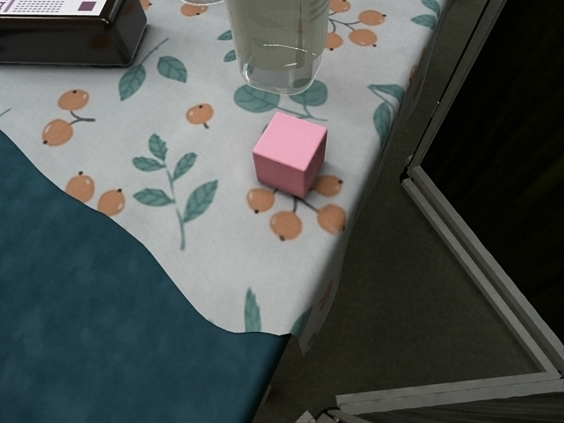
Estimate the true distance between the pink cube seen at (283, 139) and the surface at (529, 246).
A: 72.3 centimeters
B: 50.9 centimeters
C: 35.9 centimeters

A

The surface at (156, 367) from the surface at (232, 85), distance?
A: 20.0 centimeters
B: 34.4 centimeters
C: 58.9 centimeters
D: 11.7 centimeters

A

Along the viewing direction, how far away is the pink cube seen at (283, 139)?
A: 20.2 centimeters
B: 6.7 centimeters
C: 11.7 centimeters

A

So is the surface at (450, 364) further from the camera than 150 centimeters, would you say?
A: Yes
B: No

B

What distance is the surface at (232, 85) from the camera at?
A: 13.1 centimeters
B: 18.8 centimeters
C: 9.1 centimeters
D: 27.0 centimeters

D

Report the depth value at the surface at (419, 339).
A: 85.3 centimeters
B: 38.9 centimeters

A

